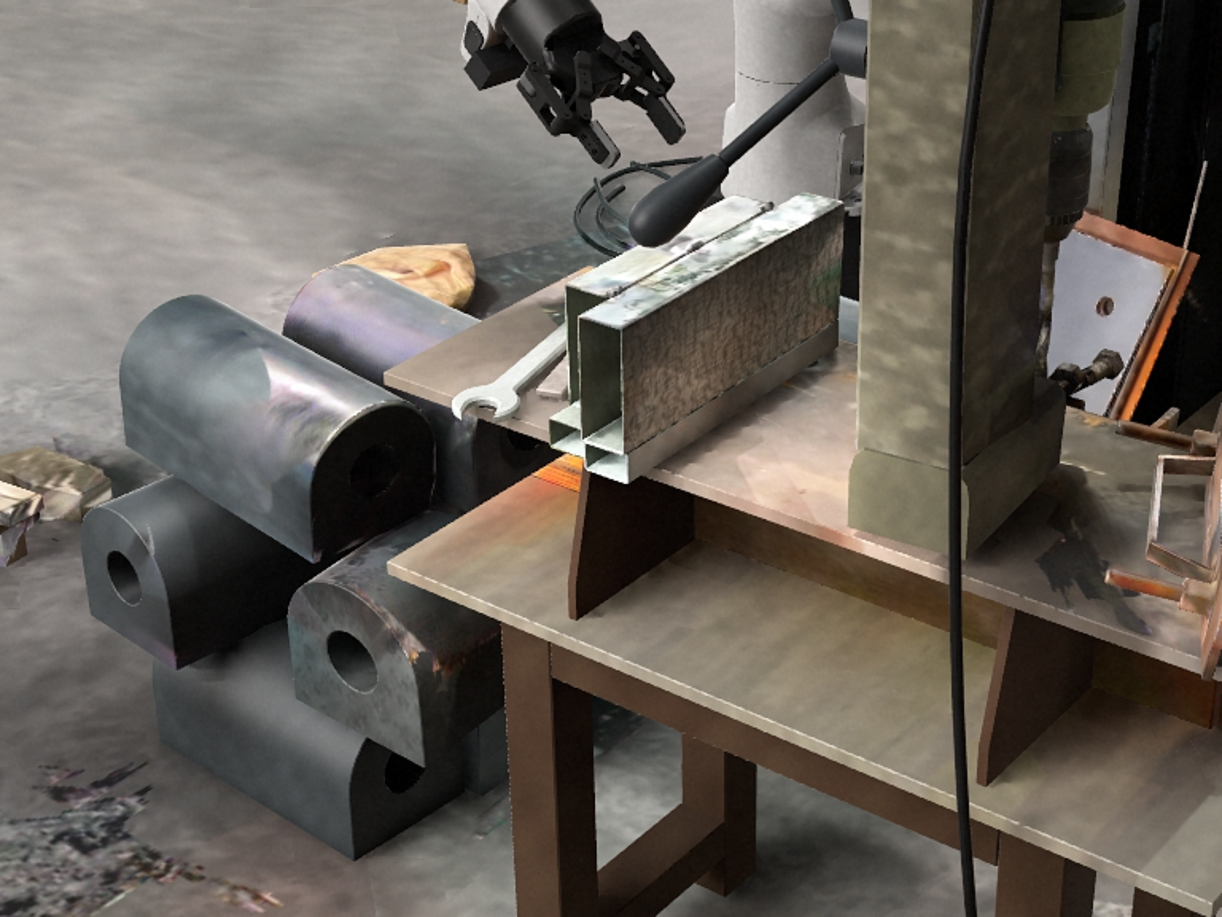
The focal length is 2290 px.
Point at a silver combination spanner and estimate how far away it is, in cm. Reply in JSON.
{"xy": [508, 387], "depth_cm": 167.6}
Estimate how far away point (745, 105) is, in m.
2.330
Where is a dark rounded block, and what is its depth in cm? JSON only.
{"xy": [260, 411], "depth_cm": 207.6}
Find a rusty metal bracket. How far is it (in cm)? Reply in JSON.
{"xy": [1200, 462], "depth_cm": 150.2}
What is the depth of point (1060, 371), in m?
1.893
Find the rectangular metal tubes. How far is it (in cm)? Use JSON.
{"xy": [640, 316], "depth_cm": 152.2}
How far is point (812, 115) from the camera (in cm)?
231.2
